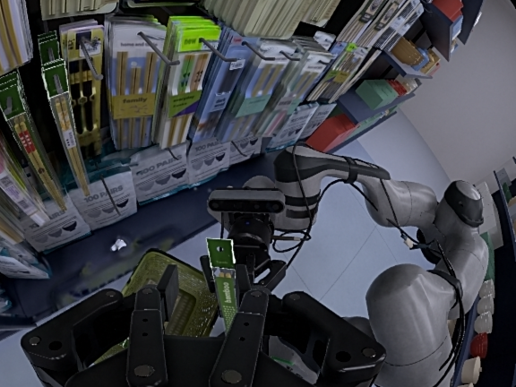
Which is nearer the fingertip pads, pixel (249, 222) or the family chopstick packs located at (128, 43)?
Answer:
pixel (249, 222)
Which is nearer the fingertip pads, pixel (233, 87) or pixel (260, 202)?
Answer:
pixel (260, 202)
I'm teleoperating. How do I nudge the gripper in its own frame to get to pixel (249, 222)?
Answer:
right by 5.6 cm, down by 2.2 cm, forward by 24.0 cm
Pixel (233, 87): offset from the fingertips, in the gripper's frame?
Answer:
right by 3.2 cm, up by 22.7 cm, forward by 31.2 cm
